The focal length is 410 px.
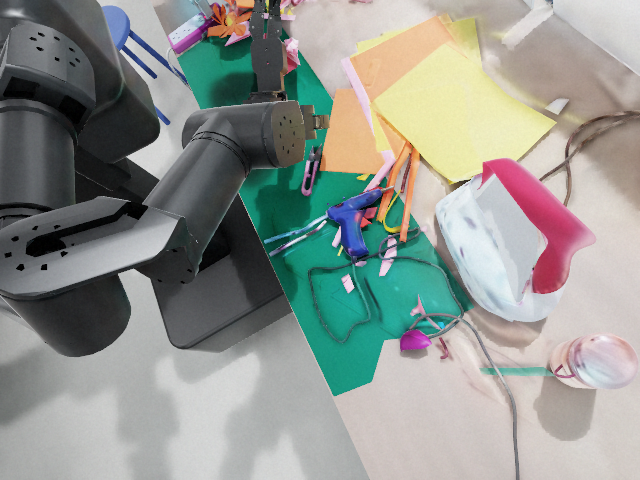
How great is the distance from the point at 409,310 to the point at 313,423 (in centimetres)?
89.7

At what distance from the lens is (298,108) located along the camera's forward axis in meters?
0.519

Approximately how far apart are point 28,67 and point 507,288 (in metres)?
0.649

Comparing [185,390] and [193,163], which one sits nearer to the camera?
[193,163]

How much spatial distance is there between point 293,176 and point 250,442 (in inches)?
42.07

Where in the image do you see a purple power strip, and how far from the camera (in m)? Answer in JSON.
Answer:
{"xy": [194, 31], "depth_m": 1.088}

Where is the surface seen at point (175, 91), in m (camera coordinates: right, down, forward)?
(-0.759, -0.780, 2.159)

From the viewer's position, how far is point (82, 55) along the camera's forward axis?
0.506 meters

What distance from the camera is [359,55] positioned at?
933mm

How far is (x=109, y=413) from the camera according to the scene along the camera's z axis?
5.522 ft

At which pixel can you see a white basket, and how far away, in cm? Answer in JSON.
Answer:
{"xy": [509, 274], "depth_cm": 69.6}

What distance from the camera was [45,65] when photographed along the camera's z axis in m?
0.441

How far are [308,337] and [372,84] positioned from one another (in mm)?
555

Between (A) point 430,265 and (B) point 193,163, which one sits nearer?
(B) point 193,163

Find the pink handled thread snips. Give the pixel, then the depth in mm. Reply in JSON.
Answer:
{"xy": [316, 160], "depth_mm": 878}

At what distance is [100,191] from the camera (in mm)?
896

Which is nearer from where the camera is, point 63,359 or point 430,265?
point 430,265

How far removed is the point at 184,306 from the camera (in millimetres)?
1367

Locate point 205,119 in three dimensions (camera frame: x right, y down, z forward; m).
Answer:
(-0.135, -0.142, 0.484)

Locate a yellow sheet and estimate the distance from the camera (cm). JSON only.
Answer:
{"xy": [446, 101], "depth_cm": 82.8}

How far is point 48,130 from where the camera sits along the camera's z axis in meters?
0.435
